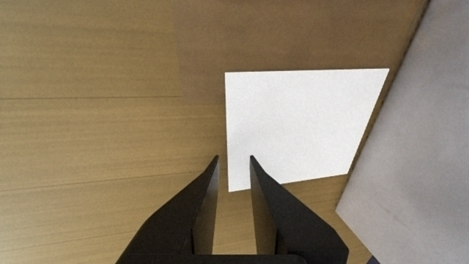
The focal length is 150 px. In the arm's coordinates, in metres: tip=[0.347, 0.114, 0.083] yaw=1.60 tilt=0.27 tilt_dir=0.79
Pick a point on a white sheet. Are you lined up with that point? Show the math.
White sheet: at (270, 116)
Spot straight below the gripper: (232, 153)
Offset right in the image ≈ 0.034 m
Offset up in the image ≈ 0.032 m
Image right, in the arm's axes = (cos(yaw), sin(yaw)) = (cos(1.60), sin(1.60)) = (-0.029, 1.000)
Image up, in the arm's axes = (-sin(yaw), cos(yaw)) = (-1.000, -0.029)
Move = offset right * image right + offset up * image up = 0.034 * (-0.029, 1.000) + 0.032 * (-1.000, -0.029) = (-0.033, 0.033) m
New position = tip + move = (0.347, 0.114) + (-0.033, 0.033) = (0.314, 0.147) m
Distance to move = sqrt((-0.033)^2 + 0.033^2) = 0.047 m
Lined up (within 0.02 m)? 0.047 >= 0.02, so no
